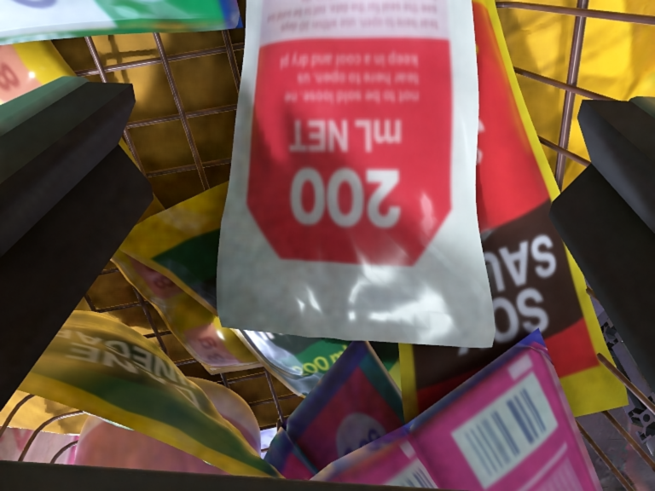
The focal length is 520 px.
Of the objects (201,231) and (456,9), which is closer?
(456,9)

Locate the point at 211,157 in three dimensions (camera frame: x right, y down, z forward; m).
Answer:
(-0.046, -0.035, 0.202)

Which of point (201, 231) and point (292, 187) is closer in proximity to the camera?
point (292, 187)

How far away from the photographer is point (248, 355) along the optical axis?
0.768 feet

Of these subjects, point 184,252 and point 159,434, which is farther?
point 184,252

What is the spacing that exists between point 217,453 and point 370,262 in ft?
0.212

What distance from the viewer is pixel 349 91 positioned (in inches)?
5.35

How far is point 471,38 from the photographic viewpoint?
136 mm

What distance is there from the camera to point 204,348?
0.231 metres

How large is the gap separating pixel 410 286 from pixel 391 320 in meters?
0.013

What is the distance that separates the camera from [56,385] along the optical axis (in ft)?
0.328

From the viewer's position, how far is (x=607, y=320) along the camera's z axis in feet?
1.618

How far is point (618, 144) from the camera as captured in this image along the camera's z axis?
0.070m

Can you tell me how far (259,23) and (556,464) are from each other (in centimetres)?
15.9

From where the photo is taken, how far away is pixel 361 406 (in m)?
0.183

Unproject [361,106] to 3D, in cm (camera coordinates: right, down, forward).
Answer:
(0.9, -3.7, 13.6)

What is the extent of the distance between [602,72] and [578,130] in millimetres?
23
